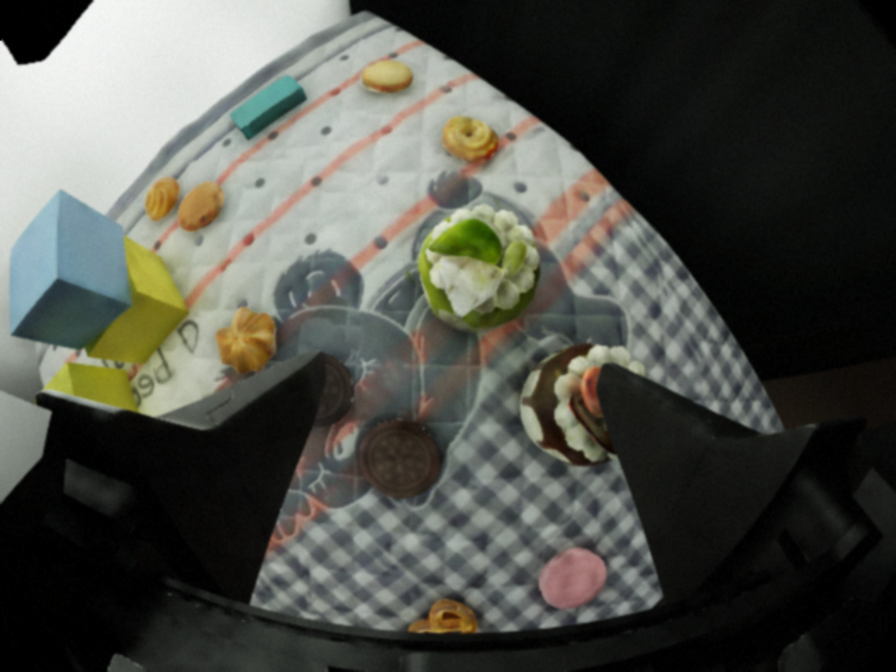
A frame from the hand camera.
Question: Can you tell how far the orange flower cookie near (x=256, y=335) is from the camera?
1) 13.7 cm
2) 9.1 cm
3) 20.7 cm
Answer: 3)

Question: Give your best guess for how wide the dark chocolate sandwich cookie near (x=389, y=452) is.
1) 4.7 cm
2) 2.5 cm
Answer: 1)

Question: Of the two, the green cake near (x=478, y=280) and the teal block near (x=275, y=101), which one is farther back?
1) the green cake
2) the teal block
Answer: 2)

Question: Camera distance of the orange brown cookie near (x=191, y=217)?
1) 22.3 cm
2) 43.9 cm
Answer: 1)

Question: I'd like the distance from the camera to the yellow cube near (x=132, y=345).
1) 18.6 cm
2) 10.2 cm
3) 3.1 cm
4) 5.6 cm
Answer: 1)

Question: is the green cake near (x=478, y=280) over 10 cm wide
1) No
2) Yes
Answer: 1)

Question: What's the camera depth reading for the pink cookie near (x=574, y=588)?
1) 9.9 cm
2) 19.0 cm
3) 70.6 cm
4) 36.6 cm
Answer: 2)

